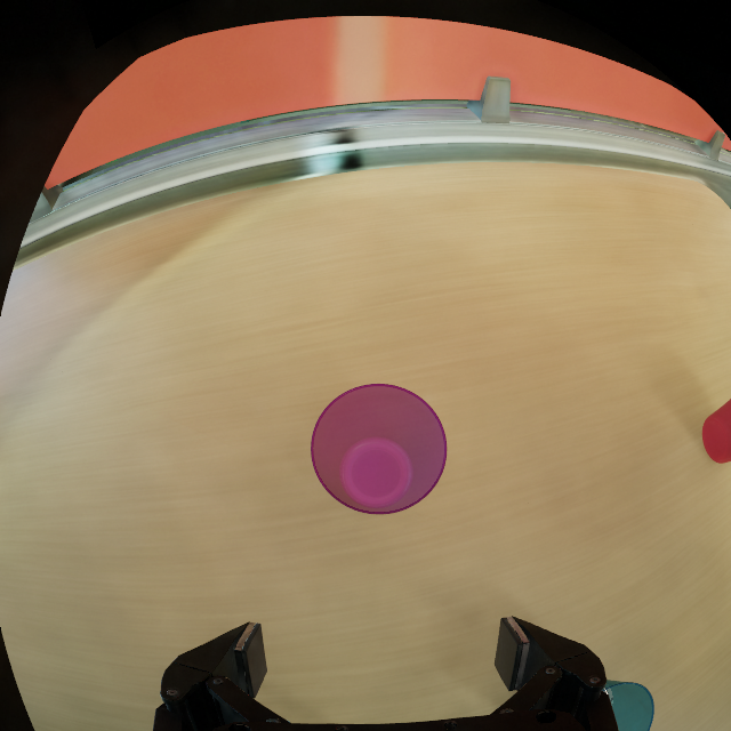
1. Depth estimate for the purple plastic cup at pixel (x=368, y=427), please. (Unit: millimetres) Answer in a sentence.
It's about 273 mm away.
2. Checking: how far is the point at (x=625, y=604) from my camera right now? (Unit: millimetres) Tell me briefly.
220 mm, roughly.
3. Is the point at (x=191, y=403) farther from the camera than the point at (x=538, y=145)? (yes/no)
No.
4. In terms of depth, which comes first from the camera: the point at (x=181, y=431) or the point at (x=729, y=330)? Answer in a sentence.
The point at (x=181, y=431) sits closer.
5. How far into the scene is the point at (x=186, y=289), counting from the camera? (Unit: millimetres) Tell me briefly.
About 367 mm from the camera.
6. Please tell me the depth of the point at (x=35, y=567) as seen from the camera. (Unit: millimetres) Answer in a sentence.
It's 227 mm away.
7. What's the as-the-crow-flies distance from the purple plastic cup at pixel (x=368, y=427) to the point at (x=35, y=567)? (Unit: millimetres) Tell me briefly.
Close to 353 mm.
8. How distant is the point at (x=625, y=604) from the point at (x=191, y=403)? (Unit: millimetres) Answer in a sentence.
They're about 417 mm apart.
